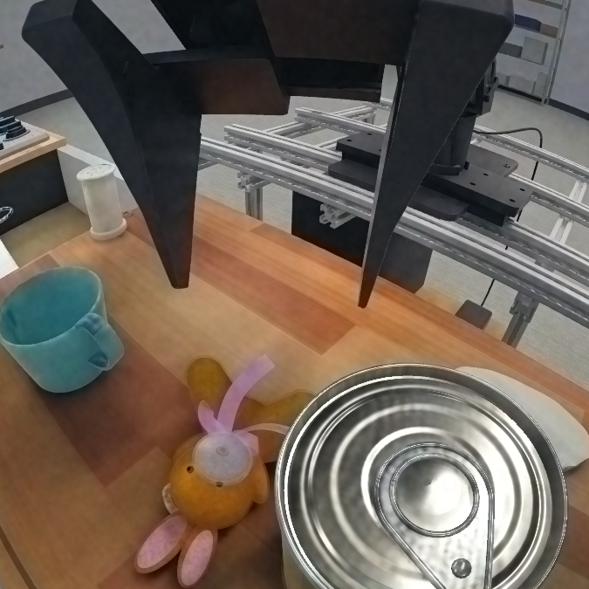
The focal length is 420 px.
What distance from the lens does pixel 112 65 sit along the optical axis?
0.100m

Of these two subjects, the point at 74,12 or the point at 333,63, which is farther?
the point at 333,63

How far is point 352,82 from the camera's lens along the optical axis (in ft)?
0.499

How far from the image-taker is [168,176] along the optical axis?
0.484ft

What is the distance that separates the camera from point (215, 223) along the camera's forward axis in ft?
1.012

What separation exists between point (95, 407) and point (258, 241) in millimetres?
160

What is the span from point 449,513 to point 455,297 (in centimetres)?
110.4

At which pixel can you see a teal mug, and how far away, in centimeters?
(44,317), 20.0 centimeters

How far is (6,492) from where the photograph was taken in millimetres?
137

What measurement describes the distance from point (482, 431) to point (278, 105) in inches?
5.59

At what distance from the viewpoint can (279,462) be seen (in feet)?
0.265

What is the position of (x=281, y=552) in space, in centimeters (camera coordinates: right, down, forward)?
(-0.6, 9.3, 13.0)

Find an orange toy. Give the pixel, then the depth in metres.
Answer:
(226, 451), 0.123 metres

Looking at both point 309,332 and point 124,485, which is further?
point 309,332

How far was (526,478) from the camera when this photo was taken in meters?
0.078

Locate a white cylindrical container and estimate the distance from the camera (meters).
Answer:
[110,218], 0.285 meters

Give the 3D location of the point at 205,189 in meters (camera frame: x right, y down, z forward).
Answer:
(-0.353, -0.414, 1.585)

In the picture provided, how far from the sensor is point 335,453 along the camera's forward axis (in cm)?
8.6

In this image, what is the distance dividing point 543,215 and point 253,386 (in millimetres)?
1816

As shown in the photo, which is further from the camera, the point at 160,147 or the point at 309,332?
the point at 309,332
